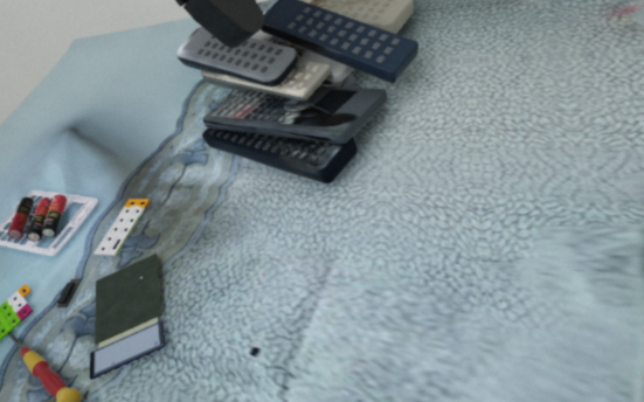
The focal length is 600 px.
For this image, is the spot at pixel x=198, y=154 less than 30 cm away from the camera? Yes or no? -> No.
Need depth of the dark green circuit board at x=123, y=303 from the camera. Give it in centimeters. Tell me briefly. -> 46.7 cm, roughly.
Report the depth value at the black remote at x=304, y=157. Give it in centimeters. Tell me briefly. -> Roughly 48.4 cm from the viewpoint.
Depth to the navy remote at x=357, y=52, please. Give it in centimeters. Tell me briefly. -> Approximately 52.1 cm.
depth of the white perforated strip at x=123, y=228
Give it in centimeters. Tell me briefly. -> Depth: 53.6 cm.
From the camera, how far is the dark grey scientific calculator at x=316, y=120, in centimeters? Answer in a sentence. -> It's roughly 49.8 cm from the lens.
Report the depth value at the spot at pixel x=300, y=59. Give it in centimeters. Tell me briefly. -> Close to 55.9 cm.
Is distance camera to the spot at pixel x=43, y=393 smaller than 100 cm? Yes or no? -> Yes.
